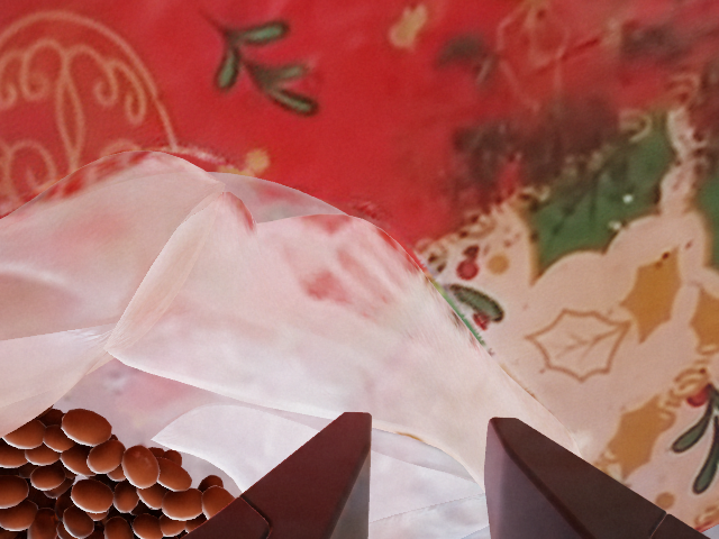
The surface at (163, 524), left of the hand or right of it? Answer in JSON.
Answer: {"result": "left"}
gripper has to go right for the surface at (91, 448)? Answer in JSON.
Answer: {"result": false}
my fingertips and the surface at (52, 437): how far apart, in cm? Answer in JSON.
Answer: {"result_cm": 9.7}
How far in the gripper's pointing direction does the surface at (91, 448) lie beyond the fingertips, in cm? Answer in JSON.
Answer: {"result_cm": 5.2}
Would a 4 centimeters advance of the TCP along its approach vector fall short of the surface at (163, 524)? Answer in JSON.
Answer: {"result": true}
